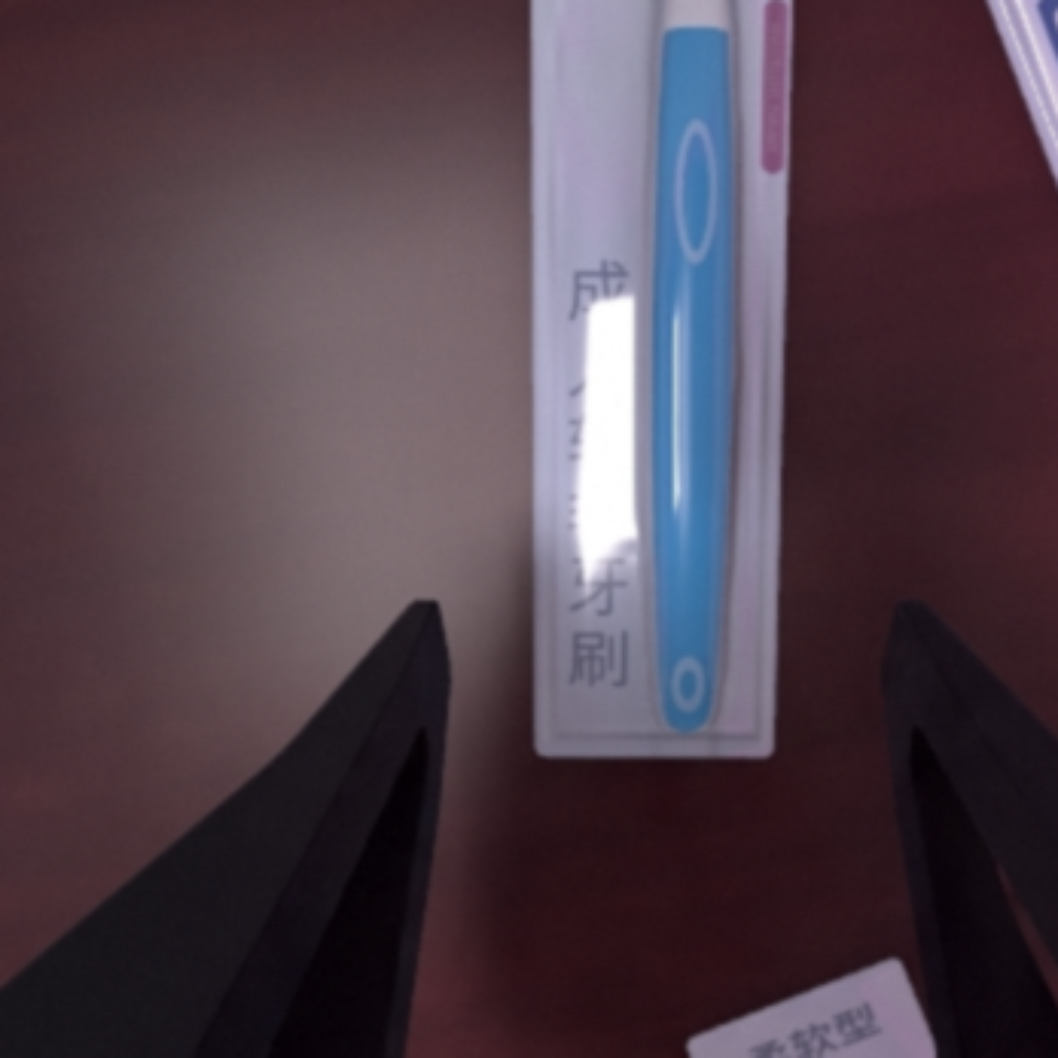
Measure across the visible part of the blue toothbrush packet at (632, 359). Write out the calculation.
Real size ≈ 4.0 cm
Edges: (534, 359), (783, 359)
Apparent size = 783 - 534 = 249 px
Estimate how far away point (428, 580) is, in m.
0.17
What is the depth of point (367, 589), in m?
0.17
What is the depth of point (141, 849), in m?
0.17
